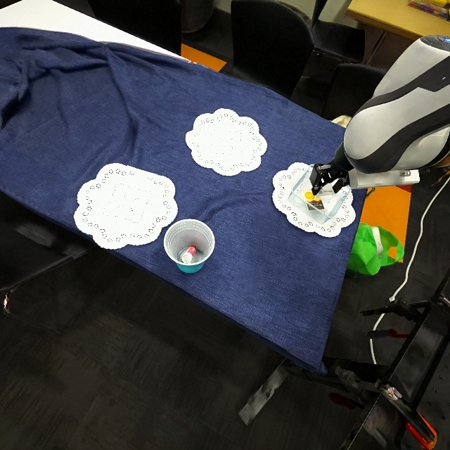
Is the white doily near (152, 212)'s width under 60 cm? Answer yes or no.
yes

depth from camera for the clear plastic container near (301, 205)
Report lengths in cm. No need to be exact.
63

Guess how far the white doily near (152, 212) is from the lens. Report lengths in cm. No need to be exact.
60

How far are the white doily near (152, 212) and the clear plastic container near (301, 205) from each other? Report lengths in cm. No need to be exact.
39

